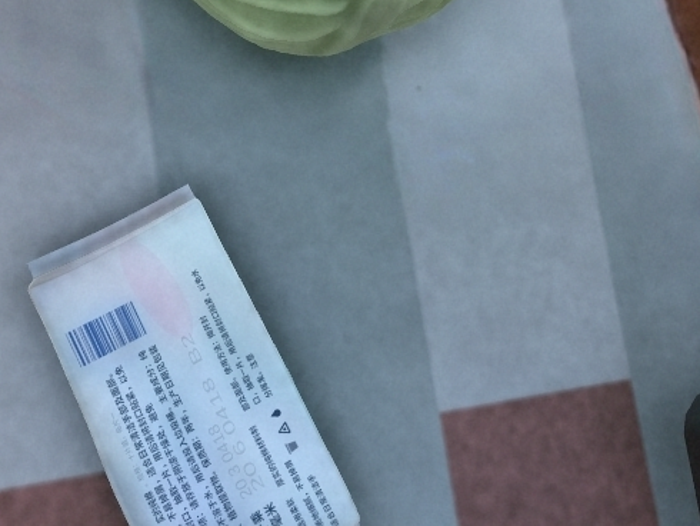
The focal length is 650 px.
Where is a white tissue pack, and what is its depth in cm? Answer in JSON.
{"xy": [200, 422], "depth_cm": 13.8}
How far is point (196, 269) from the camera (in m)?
0.142
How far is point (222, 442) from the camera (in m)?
0.138
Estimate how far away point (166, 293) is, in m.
0.140
